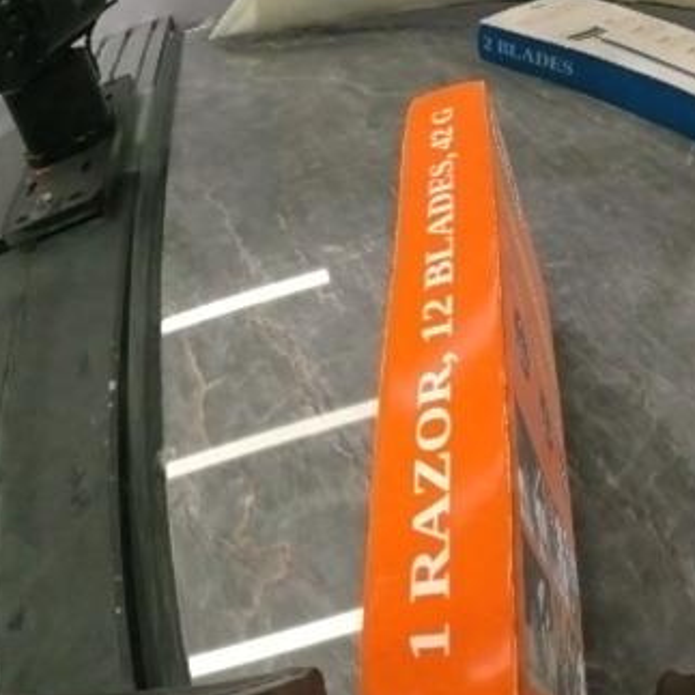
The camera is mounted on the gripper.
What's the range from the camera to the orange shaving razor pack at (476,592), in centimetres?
The orange shaving razor pack at (476,592) sits about 7.9cm away.
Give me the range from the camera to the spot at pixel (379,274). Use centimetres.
Approximately 27.7cm.
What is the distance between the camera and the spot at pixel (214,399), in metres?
Depth: 0.246m.
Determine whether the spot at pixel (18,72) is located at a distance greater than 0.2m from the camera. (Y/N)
Y
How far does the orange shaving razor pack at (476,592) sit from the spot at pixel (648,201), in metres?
approx 0.274m
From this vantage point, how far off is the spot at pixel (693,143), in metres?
0.326m, roughly.
